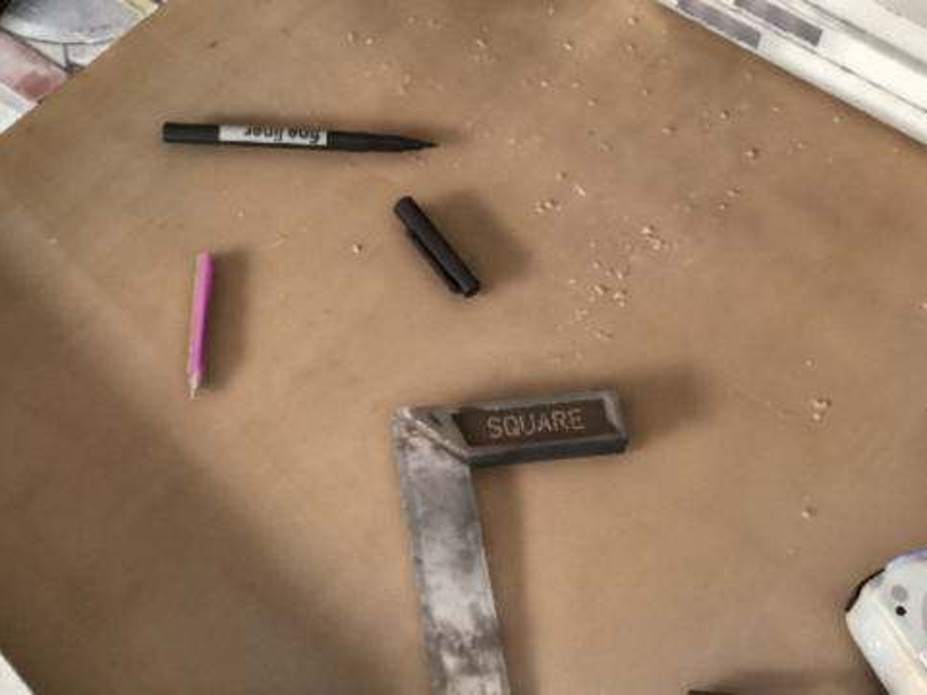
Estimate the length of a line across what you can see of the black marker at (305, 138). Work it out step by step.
Actual size ≈ 14.0 cm
Opposite edges: (162, 132), (438, 145)
Apparent size = √((438 - 162)² + (145 - 132)²) = 276 px
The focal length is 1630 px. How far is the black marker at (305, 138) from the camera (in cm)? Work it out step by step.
Distance from the camera = focal length × actual size / apparent size = 1630 × 14.0 / 276 = 82.7 cm
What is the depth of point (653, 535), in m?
0.718
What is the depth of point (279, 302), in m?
0.783
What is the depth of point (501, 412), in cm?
73.5
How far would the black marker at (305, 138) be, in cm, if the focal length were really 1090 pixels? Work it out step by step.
Distance from the camera = focal length × actual size / apparent size = 1090 × 14.0 / 276 = 55.3 cm
